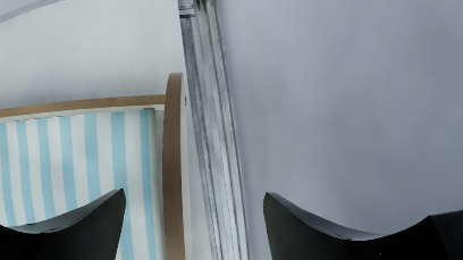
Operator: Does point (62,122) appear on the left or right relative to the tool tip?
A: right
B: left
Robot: B
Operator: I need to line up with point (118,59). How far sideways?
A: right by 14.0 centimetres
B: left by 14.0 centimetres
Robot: B
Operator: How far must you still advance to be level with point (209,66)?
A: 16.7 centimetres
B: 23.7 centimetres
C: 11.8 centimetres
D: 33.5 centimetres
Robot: D
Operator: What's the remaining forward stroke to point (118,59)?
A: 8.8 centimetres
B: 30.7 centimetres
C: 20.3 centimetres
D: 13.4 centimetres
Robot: B
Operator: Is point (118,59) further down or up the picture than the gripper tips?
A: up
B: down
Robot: A
